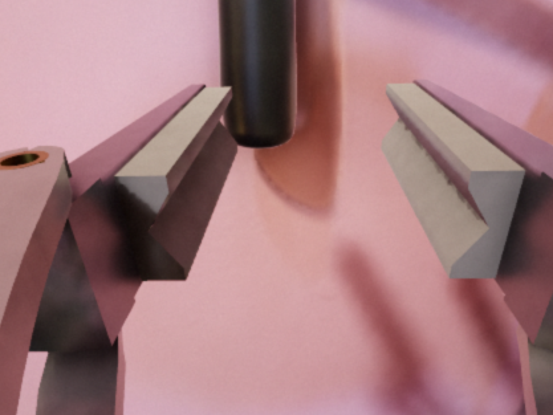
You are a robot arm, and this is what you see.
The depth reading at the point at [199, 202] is 8.0 cm.
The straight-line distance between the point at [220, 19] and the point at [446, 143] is 10.5 cm.
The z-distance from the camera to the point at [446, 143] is 6.3 cm.
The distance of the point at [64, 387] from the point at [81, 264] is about 1.6 cm.
